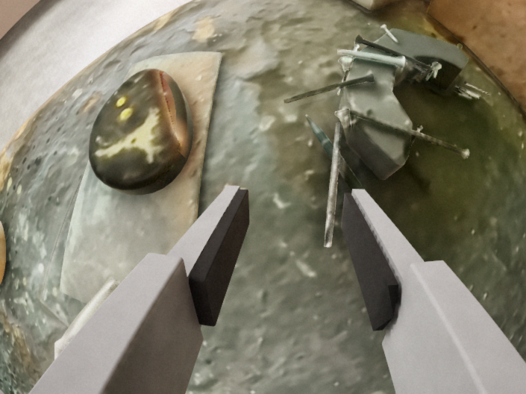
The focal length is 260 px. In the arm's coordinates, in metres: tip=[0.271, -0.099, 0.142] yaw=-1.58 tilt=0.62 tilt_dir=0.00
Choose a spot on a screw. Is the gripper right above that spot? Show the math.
Screw: at (397, 61)
Where the gripper would land: (294, 227)
Error right in the image ≈ 0.054 m
Error up in the image ≈ 0.084 m
Image right, in the arm's axes = (cos(yaw), sin(yaw)) = (cos(-1.58), sin(-1.58)) = (-0.009, -1.000)
Image up, in the arm's axes = (-sin(yaw), cos(yaw)) = (1.000, -0.009)
Move = error right × image right + error up × image up = 0.054 × (-0.009, -1.000) + 0.084 × (1.000, -0.009) = (0.084, -0.055) m
New position = tip + move = (0.271, -0.099) + (0.084, -0.055) = (0.355, -0.154) m
Length of the move = √(0.084² + (-0.055)²) = 0.100 m
Lined up (within 0.02 m)? 0.100 ≥ 0.02, so no
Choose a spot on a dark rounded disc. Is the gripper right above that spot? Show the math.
Dark rounded disc: at (133, 135)
Where the gripper would land: (294, 227)
Error right in the image ≈ -0.089 m
Error up in the image ≈ 0.041 m
Image right, in the arm's axes = (cos(yaw), sin(yaw)) = (cos(-1.58), sin(-1.58)) = (-0.009, -1.000)
Image up, in the arm's axes = (-sin(yaw), cos(yaw)) = (1.000, -0.009)
Move = error right × image right + error up × image up = -0.089 × (-0.009, -1.000) + 0.041 × (1.000, -0.009) = (0.042, 0.089) m
New position = tip + move = (0.271, -0.099) + (0.042, 0.089) = (0.313, -0.010) m
Length of the move = √(0.042² + 0.089²) = 0.098 m
Lined up (within 0.02 m)? 0.098 ≥ 0.02, so no
